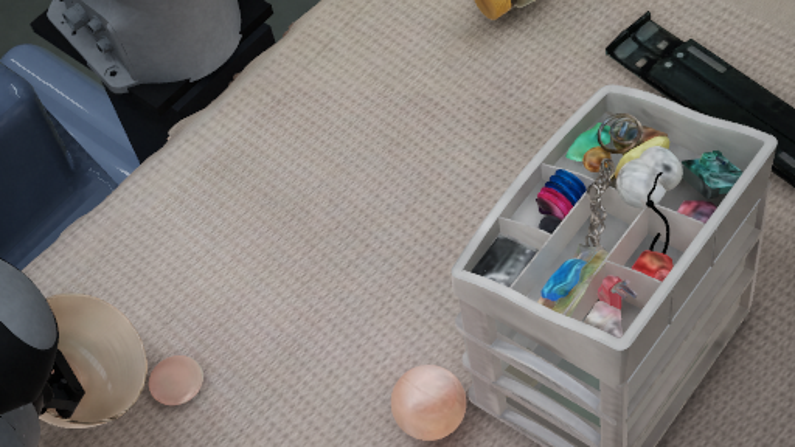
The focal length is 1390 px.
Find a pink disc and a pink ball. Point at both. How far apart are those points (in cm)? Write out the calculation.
Pink disc: at (176, 388), depth ≈ 122.7 cm
Pink ball: at (424, 388), depth ≈ 113.6 cm
Gap in the image plane ≈ 21.8 cm
Depth gap = 122.7 - 113.6 = 9.1 cm
Total distance = √(gap in the image plane² + depth gap²) = √(21.8² + 9.1²) = 23.6 cm
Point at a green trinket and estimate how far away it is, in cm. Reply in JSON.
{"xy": [583, 146], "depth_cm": 108.2}
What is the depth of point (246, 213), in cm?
133.3
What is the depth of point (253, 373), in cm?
123.3
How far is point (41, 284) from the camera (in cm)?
131.6
